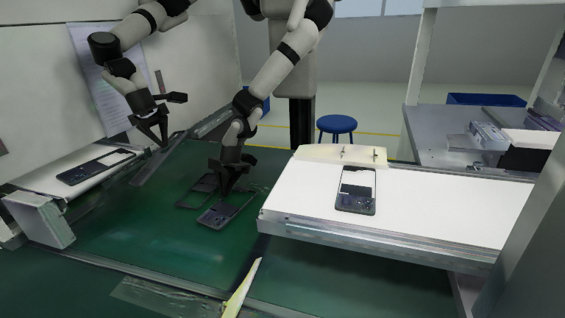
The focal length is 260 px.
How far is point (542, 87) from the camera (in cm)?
57.0
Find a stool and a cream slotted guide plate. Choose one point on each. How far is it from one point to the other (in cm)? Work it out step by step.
Stool: pixel (348, 124), depth: about 194.0 cm
Cream slotted guide plate: pixel (352, 156), depth: about 66.7 cm
Difference in the image plane: about 39.5 cm
Depth difference = 194.0 - 66.7 = 127.3 cm
Straight-line distance = sqrt(difference in the image plane^2 + depth difference^2) = sqrt(39.5^2 + 127.3^2) = 133.3 cm
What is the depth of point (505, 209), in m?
0.49
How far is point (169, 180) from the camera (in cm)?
82.4
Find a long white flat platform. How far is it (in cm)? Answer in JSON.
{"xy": [310, 190], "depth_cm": 57.3}
